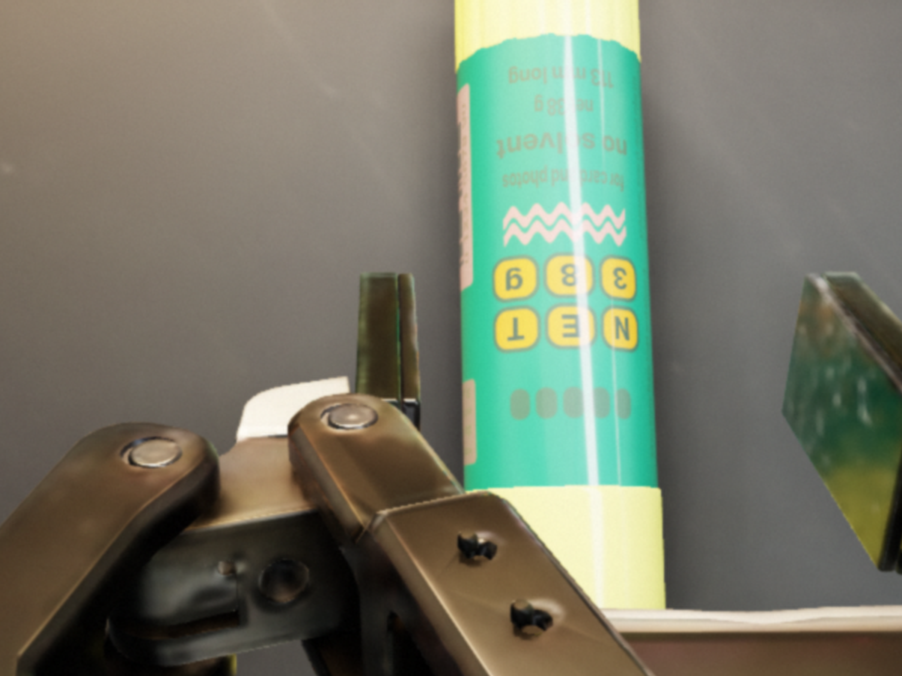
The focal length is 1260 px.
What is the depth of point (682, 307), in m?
0.216
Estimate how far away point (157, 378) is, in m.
0.212
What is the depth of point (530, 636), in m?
0.086
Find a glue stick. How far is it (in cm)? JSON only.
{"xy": [532, 217], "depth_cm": 18.7}
